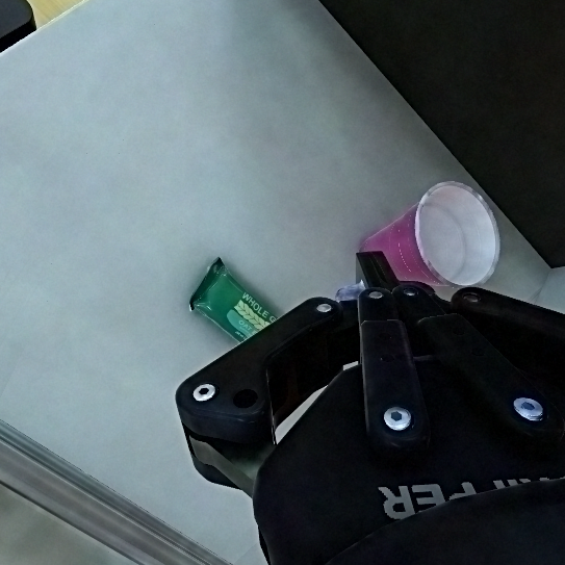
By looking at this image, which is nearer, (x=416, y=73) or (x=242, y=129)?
(x=242, y=129)

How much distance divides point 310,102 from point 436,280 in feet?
0.81

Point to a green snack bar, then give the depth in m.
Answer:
(229, 301), 0.333 m

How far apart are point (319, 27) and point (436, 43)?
5.25 inches

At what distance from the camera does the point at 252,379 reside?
91mm

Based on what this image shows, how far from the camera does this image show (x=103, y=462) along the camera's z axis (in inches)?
11.92

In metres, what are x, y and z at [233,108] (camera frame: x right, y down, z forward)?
(-0.048, -0.175, 0.385)

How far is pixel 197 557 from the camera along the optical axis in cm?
31.3

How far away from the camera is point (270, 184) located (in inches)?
15.26

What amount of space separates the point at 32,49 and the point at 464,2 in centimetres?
39.0

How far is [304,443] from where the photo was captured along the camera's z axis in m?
0.08

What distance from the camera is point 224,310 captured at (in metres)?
0.33

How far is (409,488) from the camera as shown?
0.213ft

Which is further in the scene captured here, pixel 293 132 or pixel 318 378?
pixel 293 132

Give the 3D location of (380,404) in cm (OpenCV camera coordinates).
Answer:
(2.0, 2.5, 7.4)

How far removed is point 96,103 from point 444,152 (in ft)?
1.31

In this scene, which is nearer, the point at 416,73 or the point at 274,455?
the point at 274,455

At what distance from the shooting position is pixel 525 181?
449mm
